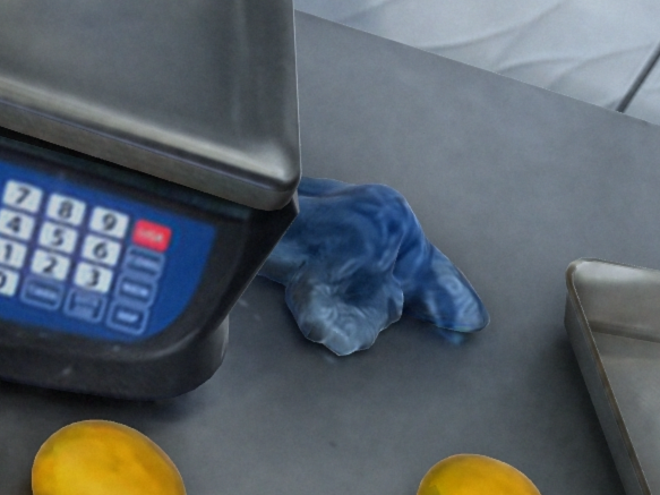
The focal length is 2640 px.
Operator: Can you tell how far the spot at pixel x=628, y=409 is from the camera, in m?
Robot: 1.38
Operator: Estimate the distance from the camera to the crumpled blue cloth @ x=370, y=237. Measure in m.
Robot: 1.32
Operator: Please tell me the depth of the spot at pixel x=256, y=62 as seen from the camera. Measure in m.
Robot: 1.24
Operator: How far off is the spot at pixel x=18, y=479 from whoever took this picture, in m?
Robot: 1.16
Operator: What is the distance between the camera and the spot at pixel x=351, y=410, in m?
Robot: 1.29
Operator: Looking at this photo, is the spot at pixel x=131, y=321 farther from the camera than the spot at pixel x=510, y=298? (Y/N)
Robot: N
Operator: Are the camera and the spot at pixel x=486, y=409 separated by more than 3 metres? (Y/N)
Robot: N
